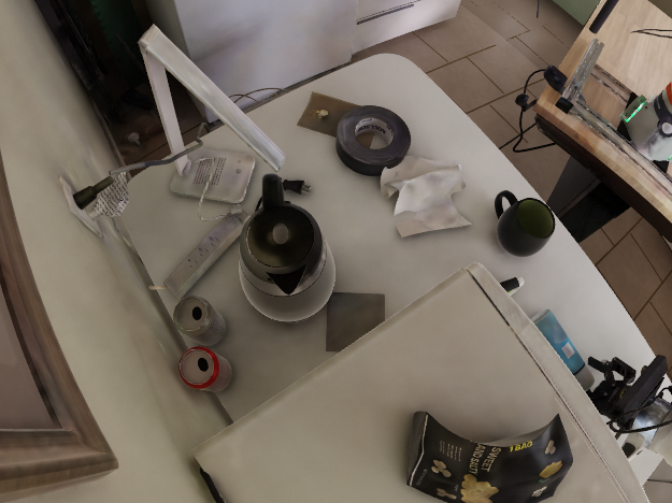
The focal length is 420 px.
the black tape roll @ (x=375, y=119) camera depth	86.4 centimeters.
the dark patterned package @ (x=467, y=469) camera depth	33.8 centimeters.
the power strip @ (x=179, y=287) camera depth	72.8 centimeters.
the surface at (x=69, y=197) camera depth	53.8 centimeters.
